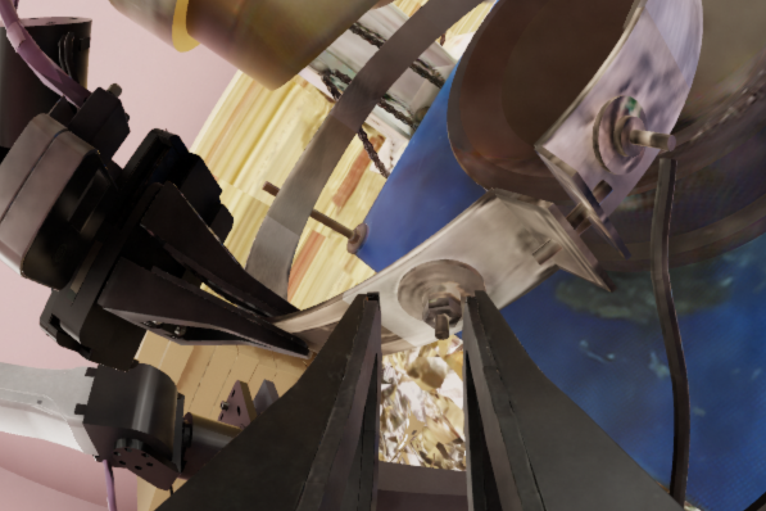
| the metal band at (521, 249) lateral offset from jaws | right by 2.5 centimetres |
| fingertips → point (168, 286) | 9.7 centimetres |
| point (81, 179) lateral offset from jaws | left by 9.3 centimetres |
| tool tip to point (289, 206) | 24.4 centimetres |
| the metal band at (521, 249) along-axis offset from the jaw tips | 1.2 centimetres |
